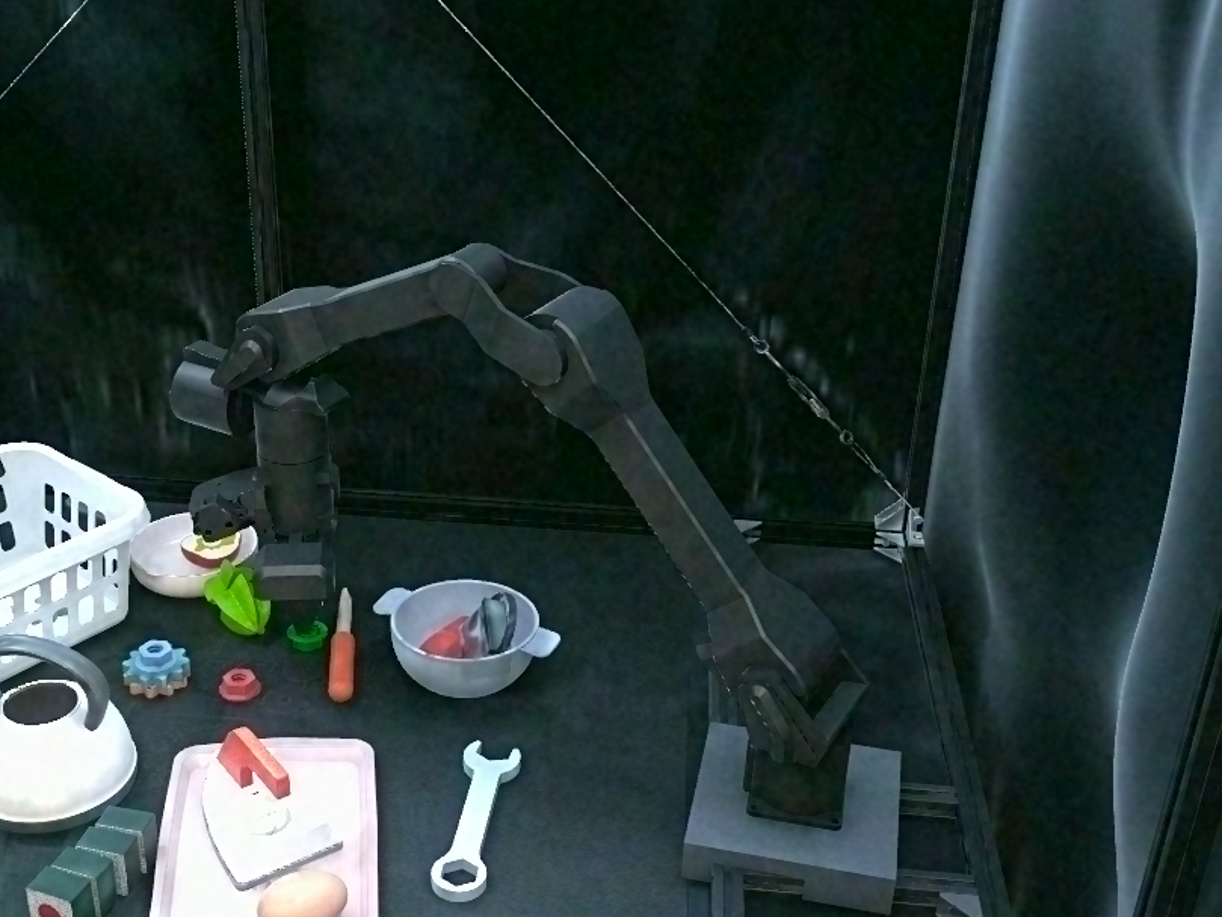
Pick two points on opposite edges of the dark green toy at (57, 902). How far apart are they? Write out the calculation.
Real size ≈ 4.9 cm
Edges: (25, 892), (96, 916)
Size in the image = √((96 − 25)² + (916 − 892)²) = 75 px
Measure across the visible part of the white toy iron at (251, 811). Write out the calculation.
Real size ≈ 6.8 cm
Edges: (210, 837), (293, 785)
Size in the image = √((293 − 210)² + (837 − 785)²) = 98 px
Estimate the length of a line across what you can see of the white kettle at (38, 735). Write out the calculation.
Real size ≈ 14.5 cm
Edges: (4, 634), (69, 828)
Size in the image = √((69 − 4)² + (828 − 634)²) = 205 px
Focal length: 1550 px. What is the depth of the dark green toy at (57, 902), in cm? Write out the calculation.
Distance = focal length × real size ÷ size in the image = 1550 × 4.9 ÷ 75 = 101.3 cm
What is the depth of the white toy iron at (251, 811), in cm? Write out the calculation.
Distance = focal length × real size ÷ size in the image = 1550 × 6.8 ÷ 98 = 107.6 cm
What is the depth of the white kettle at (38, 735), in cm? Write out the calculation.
Distance = focal length × real size ÷ size in the image = 1550 × 14.5 ÷ 205 = 109.6 cm
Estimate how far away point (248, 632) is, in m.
1.315
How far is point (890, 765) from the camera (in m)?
1.127
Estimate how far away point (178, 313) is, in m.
1.465
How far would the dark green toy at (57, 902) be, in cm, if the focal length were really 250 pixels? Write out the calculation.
Distance = focal length × real size ÷ size in the image = 250 × 4.9 ÷ 75 = 16.3 cm
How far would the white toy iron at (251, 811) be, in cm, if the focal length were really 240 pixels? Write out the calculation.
Distance = focal length × real size ÷ size in the image = 240 × 6.8 ÷ 98 = 16.7 cm
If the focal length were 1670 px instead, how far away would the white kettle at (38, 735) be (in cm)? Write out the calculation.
Distance = focal length × real size ÷ size in the image = 1670 × 14.5 ÷ 205 = 118.1 cm
